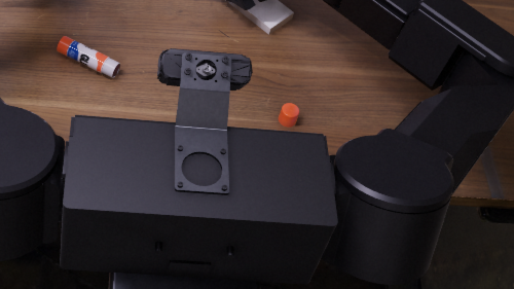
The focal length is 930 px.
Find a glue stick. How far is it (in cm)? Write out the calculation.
Pixel: (100, 60)
Opposite edges: (59, 42), (118, 71)
Size in pixels = sqrt((118 - 59)^2 + (71 - 42)^2) = 66 px
Physical size: about 9.9 cm
Distance = focal length * physical size / size in pixels = 930 * 9.9 / 66 = 139.5 cm
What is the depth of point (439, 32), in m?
1.23
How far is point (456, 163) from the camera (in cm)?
101.9
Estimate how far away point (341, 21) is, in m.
1.53
